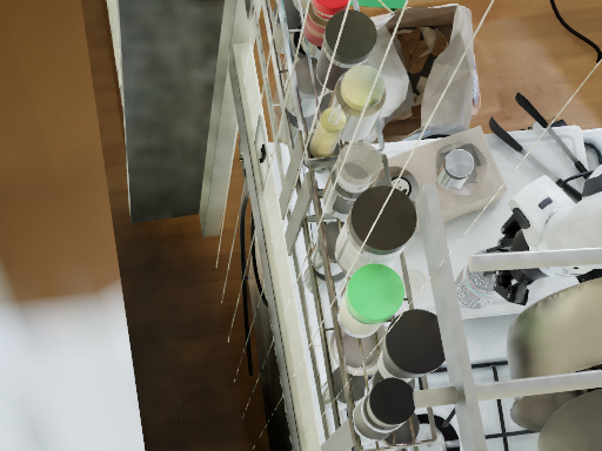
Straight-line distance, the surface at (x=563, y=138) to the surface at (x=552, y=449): 1.0 m.
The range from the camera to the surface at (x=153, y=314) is 3.2 m.
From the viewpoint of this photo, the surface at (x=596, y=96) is 3.5 m away.
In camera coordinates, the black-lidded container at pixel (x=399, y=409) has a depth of 1.4 m.
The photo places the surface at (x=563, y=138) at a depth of 2.4 m.
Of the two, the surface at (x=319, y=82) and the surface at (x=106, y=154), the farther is the surface at (x=106, y=154).
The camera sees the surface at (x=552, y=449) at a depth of 1.5 m.
